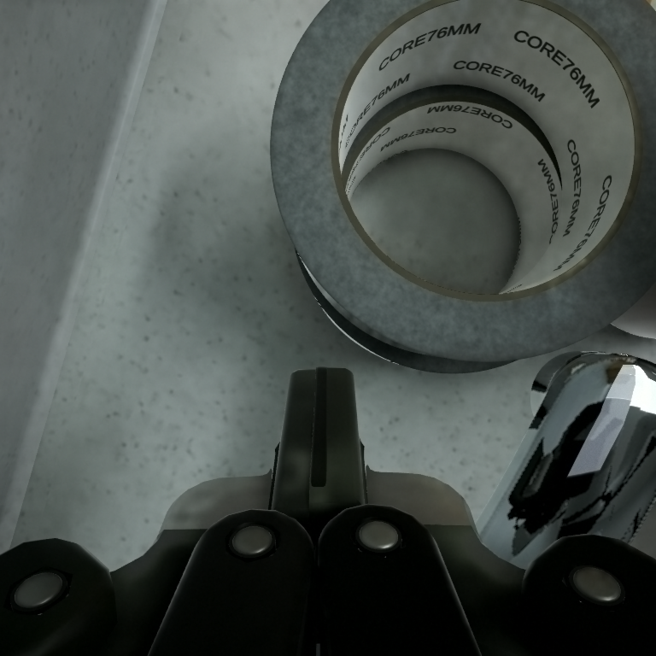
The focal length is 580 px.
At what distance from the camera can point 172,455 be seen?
0.25 metres

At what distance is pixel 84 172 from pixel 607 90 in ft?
0.64

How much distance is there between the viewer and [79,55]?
210 millimetres

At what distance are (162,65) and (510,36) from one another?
15.6cm

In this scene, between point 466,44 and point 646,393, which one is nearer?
point 646,393

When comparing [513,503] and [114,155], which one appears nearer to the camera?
[513,503]

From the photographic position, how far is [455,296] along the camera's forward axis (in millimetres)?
148

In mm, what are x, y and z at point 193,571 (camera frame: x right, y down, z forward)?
(-12, 22, 53)

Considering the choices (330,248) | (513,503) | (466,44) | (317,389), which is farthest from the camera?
(466,44)

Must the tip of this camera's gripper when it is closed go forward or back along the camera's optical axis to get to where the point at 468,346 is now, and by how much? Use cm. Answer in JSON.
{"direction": "forward", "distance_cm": 4.5}

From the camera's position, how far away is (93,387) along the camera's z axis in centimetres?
25.2

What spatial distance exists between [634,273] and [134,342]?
7.66 inches

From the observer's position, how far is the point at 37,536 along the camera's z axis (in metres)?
0.25

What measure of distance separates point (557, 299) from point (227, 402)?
0.15 meters

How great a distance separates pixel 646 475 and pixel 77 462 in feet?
0.74

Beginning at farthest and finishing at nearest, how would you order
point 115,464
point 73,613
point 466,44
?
point 115,464 → point 466,44 → point 73,613

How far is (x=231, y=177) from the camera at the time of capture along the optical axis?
9.92 inches

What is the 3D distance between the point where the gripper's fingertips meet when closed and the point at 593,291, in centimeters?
8.6

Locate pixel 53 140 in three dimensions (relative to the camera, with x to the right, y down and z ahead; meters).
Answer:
(-0.100, -0.068, 0.209)

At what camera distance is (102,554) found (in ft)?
0.82

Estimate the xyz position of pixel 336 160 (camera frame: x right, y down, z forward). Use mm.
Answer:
(2, -43, 149)

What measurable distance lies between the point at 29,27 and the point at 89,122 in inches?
2.03

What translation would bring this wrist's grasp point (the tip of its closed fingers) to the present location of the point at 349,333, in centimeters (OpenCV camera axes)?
(0.8, -1.4, 9.6)

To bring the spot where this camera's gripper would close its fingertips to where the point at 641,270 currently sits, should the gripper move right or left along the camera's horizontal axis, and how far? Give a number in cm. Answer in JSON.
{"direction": "right", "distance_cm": 8.1}

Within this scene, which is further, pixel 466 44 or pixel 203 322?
pixel 203 322

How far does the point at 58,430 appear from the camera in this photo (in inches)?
9.91

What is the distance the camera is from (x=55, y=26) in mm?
192
